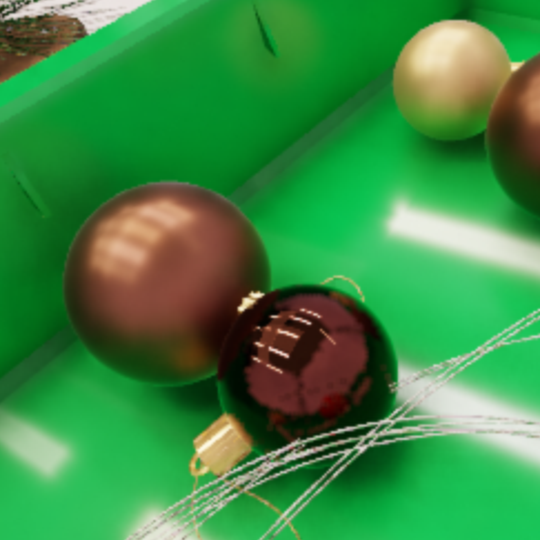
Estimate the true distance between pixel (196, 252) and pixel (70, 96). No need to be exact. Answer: about 5 cm
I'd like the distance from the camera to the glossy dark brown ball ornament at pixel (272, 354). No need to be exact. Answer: about 10 cm
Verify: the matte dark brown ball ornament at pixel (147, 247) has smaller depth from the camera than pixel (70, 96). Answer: yes
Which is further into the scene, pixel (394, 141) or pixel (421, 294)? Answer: pixel (394, 141)
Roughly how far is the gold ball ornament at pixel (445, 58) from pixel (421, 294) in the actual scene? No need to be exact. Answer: about 6 cm
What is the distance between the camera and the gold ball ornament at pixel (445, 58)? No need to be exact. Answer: about 15 cm
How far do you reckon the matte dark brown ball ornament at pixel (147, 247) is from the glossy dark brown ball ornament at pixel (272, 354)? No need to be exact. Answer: about 3 cm
